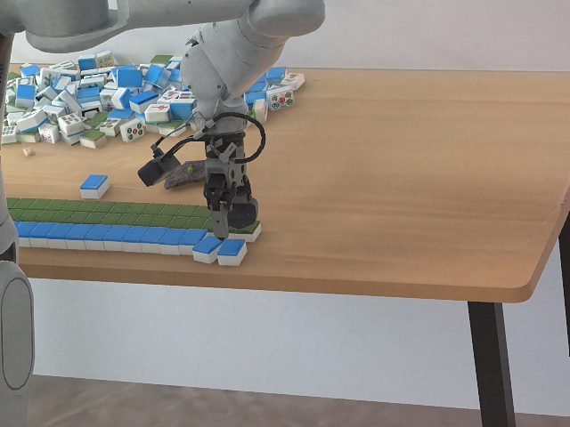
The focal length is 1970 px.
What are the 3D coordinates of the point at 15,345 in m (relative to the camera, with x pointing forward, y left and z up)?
(2.761, 0.378, -0.186)

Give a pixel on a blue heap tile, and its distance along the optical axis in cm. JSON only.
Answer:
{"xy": [21, 96], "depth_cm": 340.9}

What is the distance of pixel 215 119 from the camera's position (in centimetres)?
279.3

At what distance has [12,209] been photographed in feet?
10.27

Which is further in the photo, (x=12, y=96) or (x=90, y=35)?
(x=12, y=96)

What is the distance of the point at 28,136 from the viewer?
3.38m

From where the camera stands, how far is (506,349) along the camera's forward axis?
9.548ft

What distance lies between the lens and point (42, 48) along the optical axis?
8.331 ft

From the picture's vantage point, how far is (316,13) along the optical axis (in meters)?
2.52

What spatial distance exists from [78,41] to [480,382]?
82.5 centimetres

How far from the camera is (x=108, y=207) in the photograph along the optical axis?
308.6 centimetres

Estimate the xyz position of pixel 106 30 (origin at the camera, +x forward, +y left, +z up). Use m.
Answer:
(2.536, 0.230, 0.236)

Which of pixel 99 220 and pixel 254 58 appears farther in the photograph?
pixel 99 220

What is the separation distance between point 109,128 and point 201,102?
21.81 inches

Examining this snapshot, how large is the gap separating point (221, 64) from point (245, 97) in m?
0.60

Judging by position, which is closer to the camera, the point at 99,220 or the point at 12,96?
the point at 99,220

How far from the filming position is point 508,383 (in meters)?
2.93

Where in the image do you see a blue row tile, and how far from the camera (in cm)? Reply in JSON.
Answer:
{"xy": [232, 254], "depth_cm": 289.4}

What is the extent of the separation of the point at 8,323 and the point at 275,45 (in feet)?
1.77
